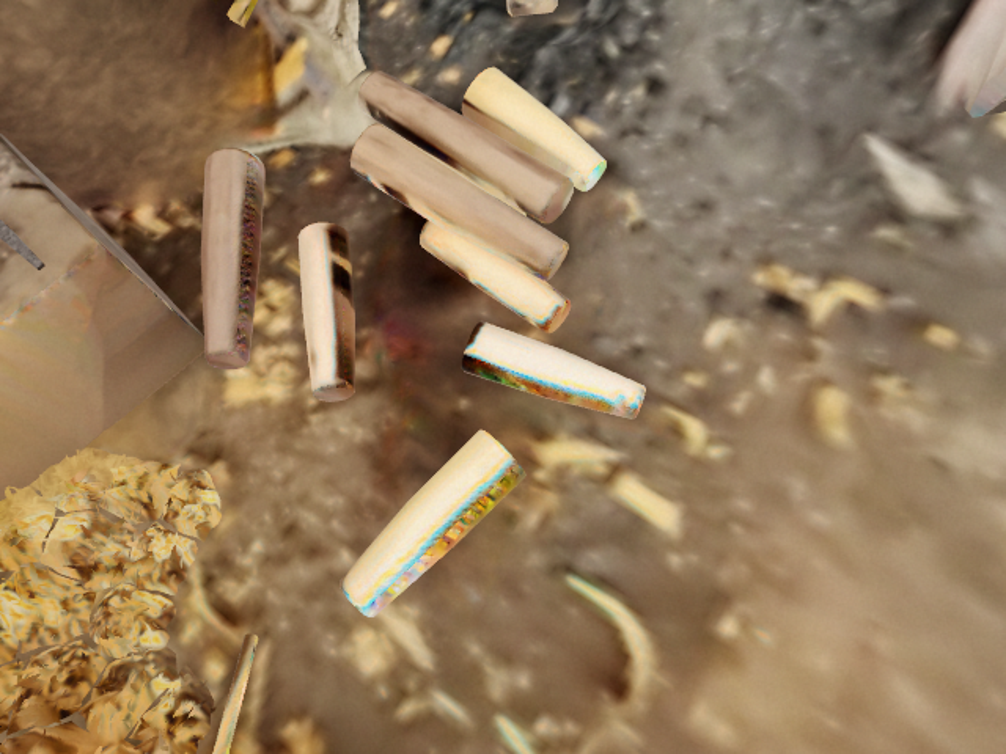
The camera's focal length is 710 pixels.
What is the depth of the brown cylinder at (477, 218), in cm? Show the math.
Real span ≈ 19.6 cm
Endpoints: (356, 141), (557, 269)
Span in the image = √((557 - 356)² + (269 - 141)²) = 238 px
Distance from the camera = focal length · real span / span in the image = 710 · 19.6 / 238 = 58.5 cm
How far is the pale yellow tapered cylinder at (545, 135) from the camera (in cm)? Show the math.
Real span ≈ 13.8 cm
Endpoints: (470, 85), (603, 174)
Span in the image = √((603 - 470)² + (174 - 85)²) = 160 px
Distance from the camera = focal length · real span / span in the image = 710 · 13.8 / 160 = 61.2 cm
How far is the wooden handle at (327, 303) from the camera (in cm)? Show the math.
Real span ≈ 15.5 cm
Endpoints: (322, 223), (335, 400)
Span in the image = √((335 - 322)² + (400 - 223)²) = 177 px
Distance from the camera = focal length · real span / span in the image = 710 · 15.5 / 177 = 62.2 cm
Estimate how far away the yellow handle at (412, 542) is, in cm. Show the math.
Real span ≈ 15.1 cm
Endpoints: (352, 603), (506, 449)
Span in the image = √((506 - 352)² + (603 - 449)²) = 218 px
Distance from the camera = focal length · real span / span in the image = 710 · 15.1 / 218 = 49.2 cm
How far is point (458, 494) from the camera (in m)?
0.504
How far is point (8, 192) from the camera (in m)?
0.480
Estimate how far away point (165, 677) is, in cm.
50.1
